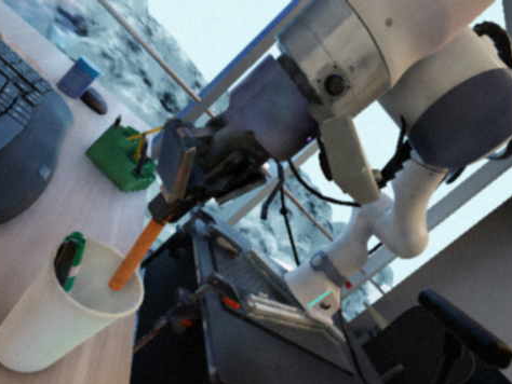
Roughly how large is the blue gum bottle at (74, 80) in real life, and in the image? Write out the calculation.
Real size ≈ 10.2 cm
Edge pixels: (64, 93), (92, 62)
Size in the image = √((92 - 64)² + (93 - 62)²) = 42 px
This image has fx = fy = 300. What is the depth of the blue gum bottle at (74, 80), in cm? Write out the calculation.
Depth = focal length · real size / size in the image = 300 · 10.2 / 42 = 72.9 cm
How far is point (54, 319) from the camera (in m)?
0.241
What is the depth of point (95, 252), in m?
0.302
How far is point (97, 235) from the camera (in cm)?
47.2
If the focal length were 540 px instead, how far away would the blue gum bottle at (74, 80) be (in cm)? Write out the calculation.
Depth = focal length · real size / size in the image = 540 · 10.2 / 42 = 131.1 cm
